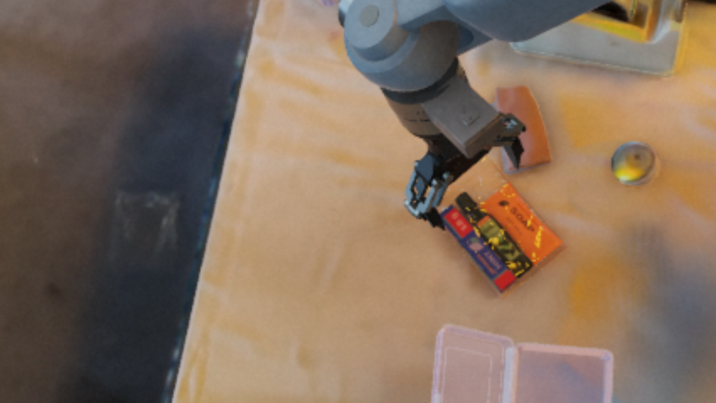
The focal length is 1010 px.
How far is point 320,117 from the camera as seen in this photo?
1.27m

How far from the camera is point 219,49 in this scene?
2.07 meters

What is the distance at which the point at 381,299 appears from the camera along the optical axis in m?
1.20

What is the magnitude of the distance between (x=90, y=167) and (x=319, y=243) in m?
0.98

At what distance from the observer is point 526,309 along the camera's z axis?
45.97 inches

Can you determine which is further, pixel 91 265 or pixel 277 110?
pixel 91 265

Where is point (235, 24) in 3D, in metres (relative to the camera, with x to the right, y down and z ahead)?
(-0.252, -0.362, 2.081)

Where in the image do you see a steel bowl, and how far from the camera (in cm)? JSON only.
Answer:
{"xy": [644, 162], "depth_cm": 117.3}

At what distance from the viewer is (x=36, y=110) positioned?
2105 millimetres

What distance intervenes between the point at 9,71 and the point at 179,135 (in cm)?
40.9

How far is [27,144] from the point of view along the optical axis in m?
2.09

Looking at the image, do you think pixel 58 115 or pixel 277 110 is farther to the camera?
pixel 58 115

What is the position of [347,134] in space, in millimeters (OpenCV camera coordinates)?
(-12, -83, 1256)

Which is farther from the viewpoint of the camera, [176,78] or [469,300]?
[176,78]

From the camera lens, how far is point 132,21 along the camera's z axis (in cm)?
211.9

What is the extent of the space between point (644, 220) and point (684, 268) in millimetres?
72

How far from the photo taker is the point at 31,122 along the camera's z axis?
2.10m

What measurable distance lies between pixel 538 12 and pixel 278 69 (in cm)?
55.7
